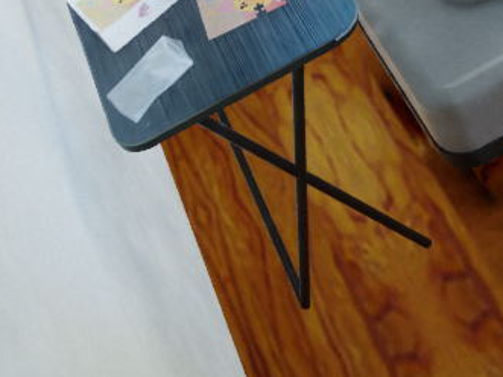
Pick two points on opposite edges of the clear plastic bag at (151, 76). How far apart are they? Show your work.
Actual size ≈ 13.4 cm
Edge pixels: (118, 111), (182, 45)
Size in pixels = √((182 − 118)² + (111 − 45)²) = 92 px
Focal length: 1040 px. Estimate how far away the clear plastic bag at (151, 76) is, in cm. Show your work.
Distance from the camera = focal length × actual size / size in pixels = 1040 × 13.4 / 92 = 151.5 cm
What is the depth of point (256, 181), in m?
2.243
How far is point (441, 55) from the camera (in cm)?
187.5
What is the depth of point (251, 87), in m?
1.425
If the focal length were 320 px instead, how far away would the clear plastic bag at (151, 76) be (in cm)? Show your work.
Distance from the camera = focal length × actual size / size in pixels = 320 × 13.4 / 92 = 46.6 cm
